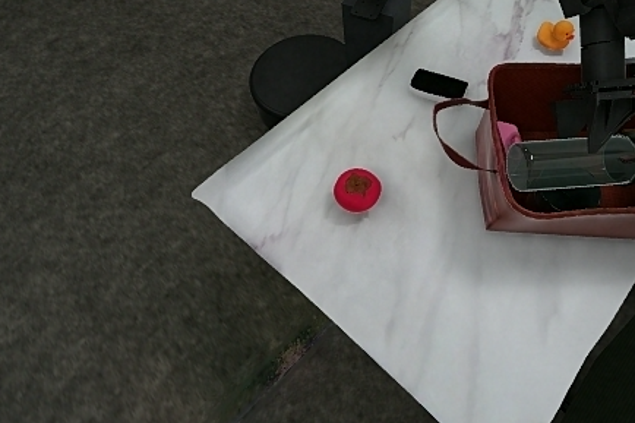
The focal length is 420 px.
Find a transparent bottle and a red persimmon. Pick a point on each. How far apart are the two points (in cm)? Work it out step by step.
Transparent bottle: at (546, 160), depth ≈ 60.6 cm
Red persimmon: at (354, 186), depth ≈ 71.9 cm
Difference in the image plane ≈ 27.6 cm
Depth difference = 71.9 - 60.6 = 11.3 cm
Distance = √(difference in the image plane² + depth difference²) = √(27.6² + 11.3²) = 29.8 cm
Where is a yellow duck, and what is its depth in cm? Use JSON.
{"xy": [564, 32], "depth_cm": 88.8}
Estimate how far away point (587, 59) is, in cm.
62.5
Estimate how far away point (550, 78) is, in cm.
71.4
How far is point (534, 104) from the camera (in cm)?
76.4
